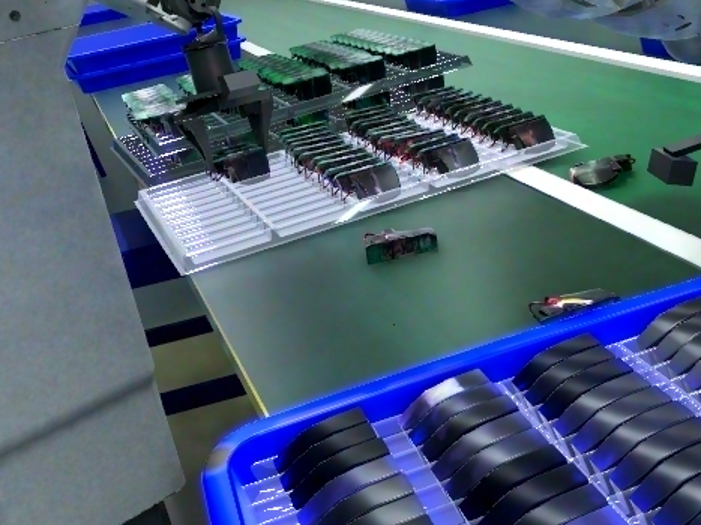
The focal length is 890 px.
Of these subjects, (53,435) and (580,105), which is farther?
(580,105)

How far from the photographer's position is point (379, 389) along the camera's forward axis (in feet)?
2.028

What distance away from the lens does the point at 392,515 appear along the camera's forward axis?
0.496 m

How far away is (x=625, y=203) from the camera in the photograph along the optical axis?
38.13 inches

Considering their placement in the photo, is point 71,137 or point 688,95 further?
point 688,95

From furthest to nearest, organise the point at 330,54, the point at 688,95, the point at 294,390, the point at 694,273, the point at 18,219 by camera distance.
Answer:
the point at 330,54 → the point at 688,95 → the point at 694,273 → the point at 294,390 → the point at 18,219

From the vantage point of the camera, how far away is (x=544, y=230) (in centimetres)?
93.0

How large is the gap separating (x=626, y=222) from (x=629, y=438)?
41.9cm

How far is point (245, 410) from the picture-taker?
210.1 centimetres

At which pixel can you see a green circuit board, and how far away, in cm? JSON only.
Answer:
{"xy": [376, 174], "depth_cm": 107.6}

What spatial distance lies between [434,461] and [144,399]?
314 mm

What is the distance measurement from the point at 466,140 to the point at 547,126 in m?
0.115

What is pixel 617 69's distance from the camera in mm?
1521

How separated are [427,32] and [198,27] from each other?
1.074 metres

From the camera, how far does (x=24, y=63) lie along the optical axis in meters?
0.650

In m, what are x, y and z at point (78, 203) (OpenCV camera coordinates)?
(-0.208, -0.046, 0.696)

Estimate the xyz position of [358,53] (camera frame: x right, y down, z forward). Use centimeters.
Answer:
(1.3, -34.6, 147.0)

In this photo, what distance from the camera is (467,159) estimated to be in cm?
110.7

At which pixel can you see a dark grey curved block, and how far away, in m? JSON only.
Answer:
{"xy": [437, 393], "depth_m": 0.606}
